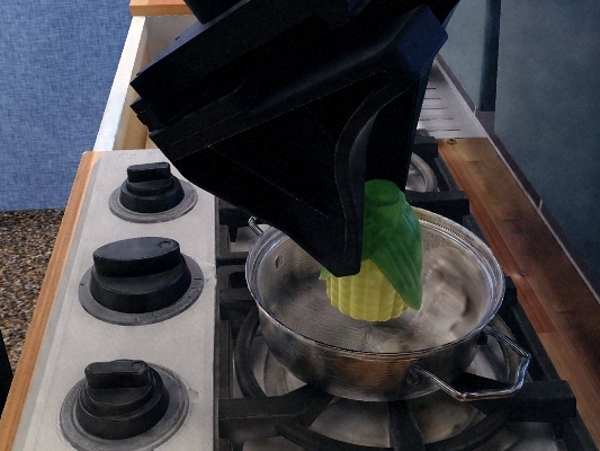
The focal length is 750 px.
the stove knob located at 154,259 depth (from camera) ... 344 mm
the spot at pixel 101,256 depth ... 342 mm
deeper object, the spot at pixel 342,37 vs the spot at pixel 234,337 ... the spot at pixel 234,337
